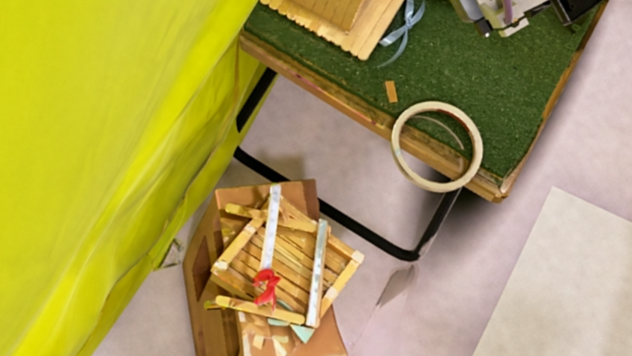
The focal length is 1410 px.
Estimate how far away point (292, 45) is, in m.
1.427
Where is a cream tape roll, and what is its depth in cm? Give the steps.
Position in the image: (444, 106)
Opposite edges: (403, 113), (469, 180)
Apparent size = sqrt((469 - 403)^2 + (180 - 113)^2) = 94 px
Real size: about 9.3 cm
Distance from the camera = focal length * real size / apparent size = 1410 * 9.3 / 94 = 139.5 cm
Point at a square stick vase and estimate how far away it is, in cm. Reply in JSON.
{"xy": [329, 4], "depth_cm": 141.8}
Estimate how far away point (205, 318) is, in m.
1.486
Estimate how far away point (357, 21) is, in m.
1.449
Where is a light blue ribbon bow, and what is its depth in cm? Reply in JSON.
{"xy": [416, 18], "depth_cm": 146.9}
